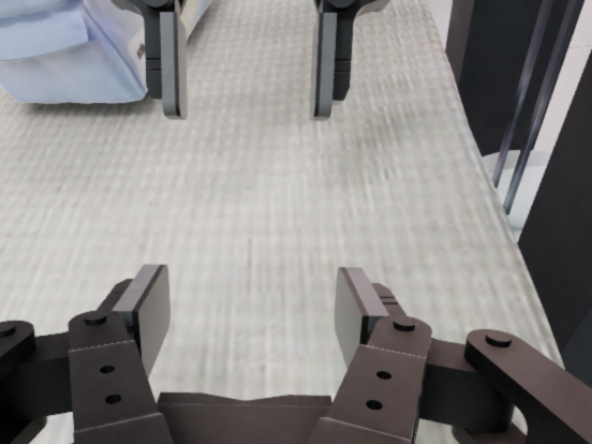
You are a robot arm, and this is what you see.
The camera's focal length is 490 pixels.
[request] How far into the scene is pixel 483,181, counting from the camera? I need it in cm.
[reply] about 24 cm
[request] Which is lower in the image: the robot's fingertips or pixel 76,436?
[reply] pixel 76,436
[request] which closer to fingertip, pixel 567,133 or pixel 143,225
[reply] pixel 143,225
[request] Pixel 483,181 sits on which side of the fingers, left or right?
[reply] right
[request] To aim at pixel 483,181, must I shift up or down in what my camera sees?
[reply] up
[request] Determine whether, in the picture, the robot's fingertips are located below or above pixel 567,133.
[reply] below
